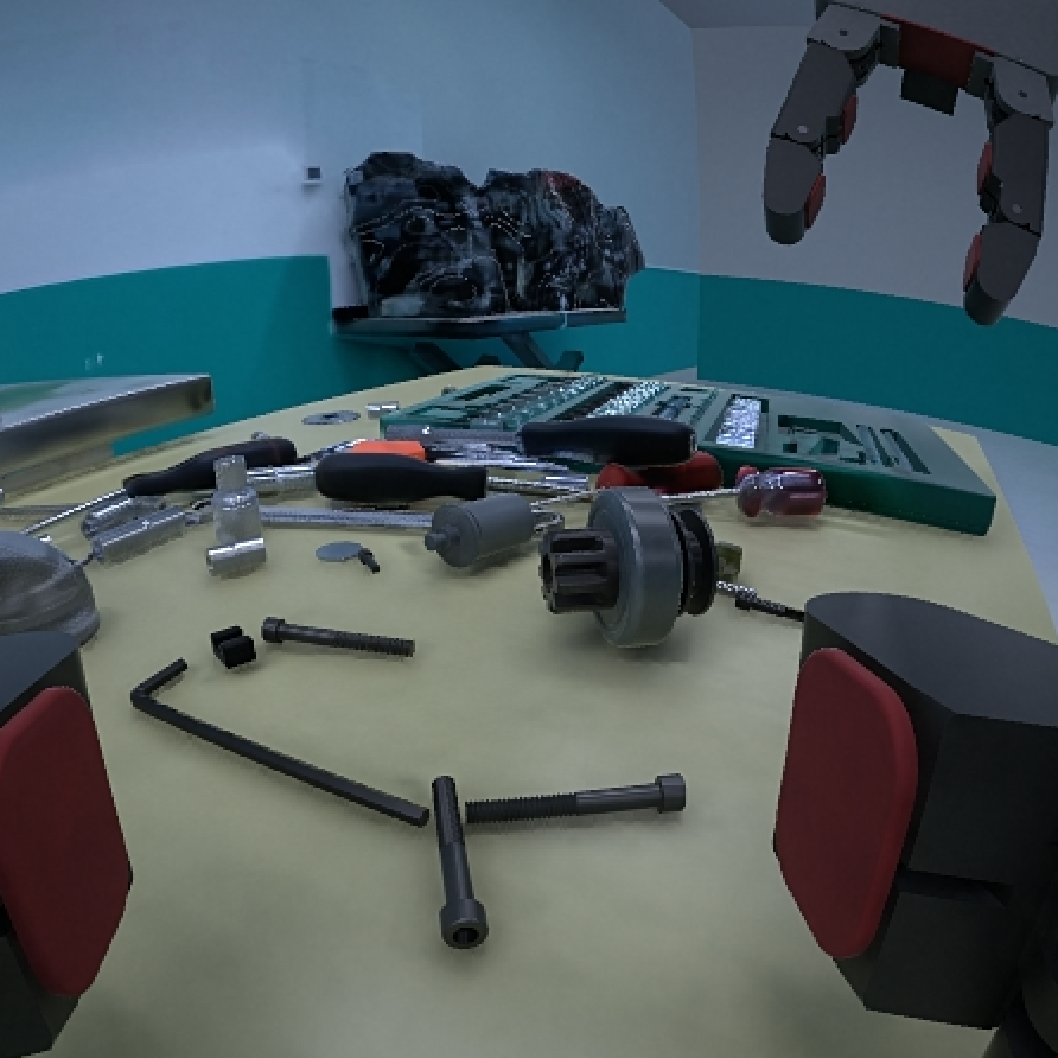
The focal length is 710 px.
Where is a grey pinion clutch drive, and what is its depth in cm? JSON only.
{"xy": [610, 568], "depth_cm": 20.2}
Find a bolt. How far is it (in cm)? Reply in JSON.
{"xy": [454, 923], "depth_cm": 11.9}
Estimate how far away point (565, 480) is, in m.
0.355
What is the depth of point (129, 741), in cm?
18.7
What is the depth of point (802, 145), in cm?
31.0
